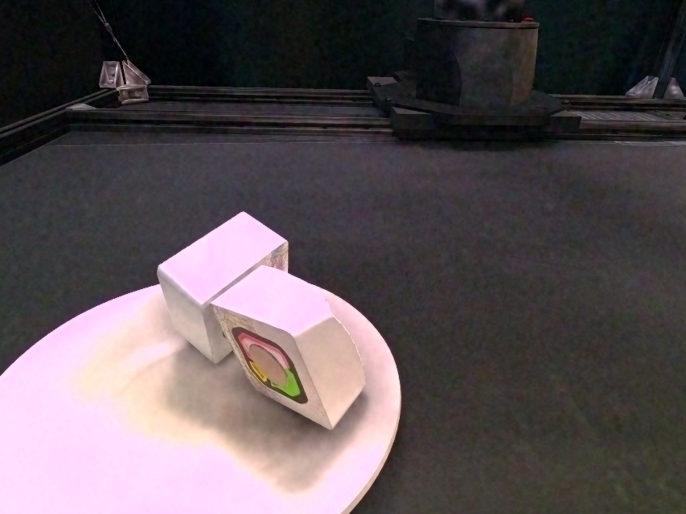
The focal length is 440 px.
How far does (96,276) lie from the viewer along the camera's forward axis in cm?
21.5

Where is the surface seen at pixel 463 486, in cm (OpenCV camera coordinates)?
(3.4, 6.4, 12.4)

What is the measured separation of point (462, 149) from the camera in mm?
434

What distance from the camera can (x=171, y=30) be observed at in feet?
1.929

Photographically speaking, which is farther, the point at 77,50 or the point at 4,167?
the point at 77,50

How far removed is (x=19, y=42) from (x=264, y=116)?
0.750ft

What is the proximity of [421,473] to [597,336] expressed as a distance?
4.14 inches

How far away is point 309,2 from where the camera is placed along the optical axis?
0.596 metres

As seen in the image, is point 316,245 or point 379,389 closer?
point 379,389

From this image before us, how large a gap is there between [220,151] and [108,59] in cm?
30.0

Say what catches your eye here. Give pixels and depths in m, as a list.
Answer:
- white blocks [293, 335]: 0.109 m

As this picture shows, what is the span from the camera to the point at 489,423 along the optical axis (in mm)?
143

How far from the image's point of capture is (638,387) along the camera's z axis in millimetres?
158

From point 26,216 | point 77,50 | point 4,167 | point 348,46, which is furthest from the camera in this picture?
point 348,46

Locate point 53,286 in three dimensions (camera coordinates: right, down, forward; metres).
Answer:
(-0.134, 0.014, 0.207)

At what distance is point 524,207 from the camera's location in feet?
1.003

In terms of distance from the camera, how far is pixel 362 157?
1.315 feet

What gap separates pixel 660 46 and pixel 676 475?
27.35 inches
